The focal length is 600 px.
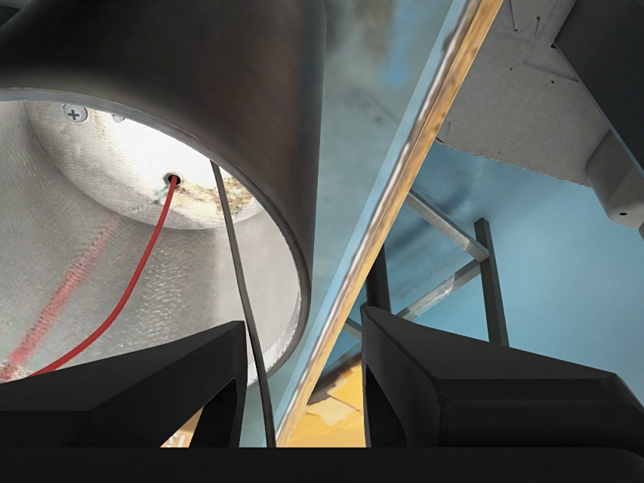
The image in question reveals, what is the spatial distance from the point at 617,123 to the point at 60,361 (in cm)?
62.9

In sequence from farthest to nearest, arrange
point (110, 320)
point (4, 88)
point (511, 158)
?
point (511, 158), point (110, 320), point (4, 88)

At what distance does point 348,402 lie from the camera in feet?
2.763

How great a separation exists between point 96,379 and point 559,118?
0.922 meters

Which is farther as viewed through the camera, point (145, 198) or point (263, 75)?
point (145, 198)

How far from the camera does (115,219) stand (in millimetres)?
211

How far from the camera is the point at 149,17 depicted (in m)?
0.129

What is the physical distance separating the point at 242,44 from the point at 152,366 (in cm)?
9.0

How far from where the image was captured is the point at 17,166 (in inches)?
7.23

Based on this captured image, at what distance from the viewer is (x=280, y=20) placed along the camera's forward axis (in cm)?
16.9

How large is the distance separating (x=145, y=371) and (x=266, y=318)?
0.090 meters

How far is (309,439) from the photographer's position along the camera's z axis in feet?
2.968

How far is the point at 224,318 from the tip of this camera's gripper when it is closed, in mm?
53

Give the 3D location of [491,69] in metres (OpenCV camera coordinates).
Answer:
(0.238, -0.242, 0.840)

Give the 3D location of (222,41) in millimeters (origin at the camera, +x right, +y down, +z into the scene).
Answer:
(-23, -45, 136)

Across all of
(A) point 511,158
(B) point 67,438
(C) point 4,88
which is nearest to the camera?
(B) point 67,438

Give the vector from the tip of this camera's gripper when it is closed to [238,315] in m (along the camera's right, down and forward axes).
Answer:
(-0.020, 0.000, 0.044)

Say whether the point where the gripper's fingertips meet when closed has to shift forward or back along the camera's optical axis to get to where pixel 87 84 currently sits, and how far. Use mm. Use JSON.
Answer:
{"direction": "back", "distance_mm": 28}

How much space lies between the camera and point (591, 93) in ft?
2.264

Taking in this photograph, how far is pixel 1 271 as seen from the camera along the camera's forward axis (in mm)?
167

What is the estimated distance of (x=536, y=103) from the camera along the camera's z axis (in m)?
0.871

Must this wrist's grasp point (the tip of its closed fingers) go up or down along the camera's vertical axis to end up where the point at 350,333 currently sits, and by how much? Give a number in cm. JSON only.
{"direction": "down", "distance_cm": 18.8}

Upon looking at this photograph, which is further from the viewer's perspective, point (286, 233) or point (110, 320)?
point (110, 320)

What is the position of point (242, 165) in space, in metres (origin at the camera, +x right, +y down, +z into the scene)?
(-0.015, -0.014, 0.112)

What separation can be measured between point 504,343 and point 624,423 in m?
1.030

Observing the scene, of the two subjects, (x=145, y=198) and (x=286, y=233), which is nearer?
(x=286, y=233)

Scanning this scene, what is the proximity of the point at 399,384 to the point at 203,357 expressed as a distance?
0.111 ft
